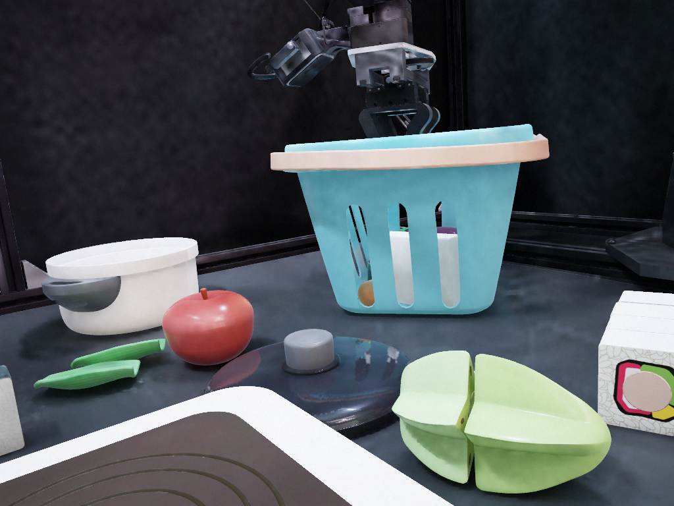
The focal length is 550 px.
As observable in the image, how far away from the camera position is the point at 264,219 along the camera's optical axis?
0.672m

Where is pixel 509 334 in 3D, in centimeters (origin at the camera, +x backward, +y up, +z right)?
(-35.1, -5.2, 11.1)

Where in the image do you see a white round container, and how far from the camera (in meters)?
(106, 274), 0.394 meters

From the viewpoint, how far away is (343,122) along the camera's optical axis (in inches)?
28.41

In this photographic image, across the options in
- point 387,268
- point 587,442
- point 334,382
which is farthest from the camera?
point 387,268

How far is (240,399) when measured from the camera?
21.2 cm

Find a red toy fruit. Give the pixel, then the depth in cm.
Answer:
[217,317], 32.1 cm

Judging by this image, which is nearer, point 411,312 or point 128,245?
point 411,312

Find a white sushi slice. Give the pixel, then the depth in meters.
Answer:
(630,325), 0.250 meters

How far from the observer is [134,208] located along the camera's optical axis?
583mm

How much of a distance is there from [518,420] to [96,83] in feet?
1.721

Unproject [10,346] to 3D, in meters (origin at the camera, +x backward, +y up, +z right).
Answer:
(-0.410, -0.070, -0.245)

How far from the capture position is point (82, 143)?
548 millimetres

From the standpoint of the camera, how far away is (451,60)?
2.613 ft

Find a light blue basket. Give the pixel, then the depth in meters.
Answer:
(401, 167), 0.324 meters

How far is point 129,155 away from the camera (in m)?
0.574

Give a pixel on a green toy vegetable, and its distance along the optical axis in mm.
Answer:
[114, 371], 309 mm

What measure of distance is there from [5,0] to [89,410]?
41.3cm

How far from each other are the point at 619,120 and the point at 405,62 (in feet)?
1.261

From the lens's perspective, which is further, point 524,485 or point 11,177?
point 11,177

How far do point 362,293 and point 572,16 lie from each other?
0.470m

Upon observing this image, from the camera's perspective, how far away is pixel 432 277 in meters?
0.382
